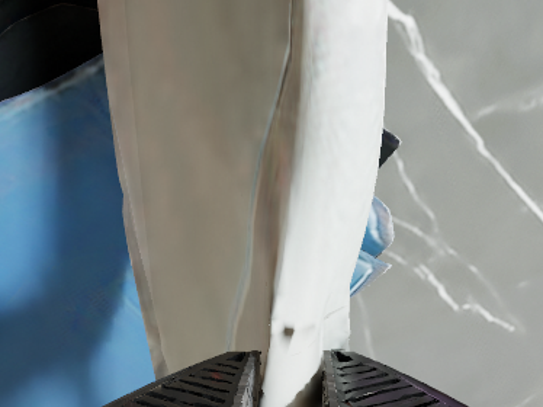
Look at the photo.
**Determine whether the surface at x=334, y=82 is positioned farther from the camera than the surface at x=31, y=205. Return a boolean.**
False

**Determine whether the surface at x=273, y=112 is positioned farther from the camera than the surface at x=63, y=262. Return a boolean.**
False

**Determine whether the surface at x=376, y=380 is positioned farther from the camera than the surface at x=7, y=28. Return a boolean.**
False

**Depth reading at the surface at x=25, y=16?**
45.1 centimetres.

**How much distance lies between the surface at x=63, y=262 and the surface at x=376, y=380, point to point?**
36.6 centimetres.

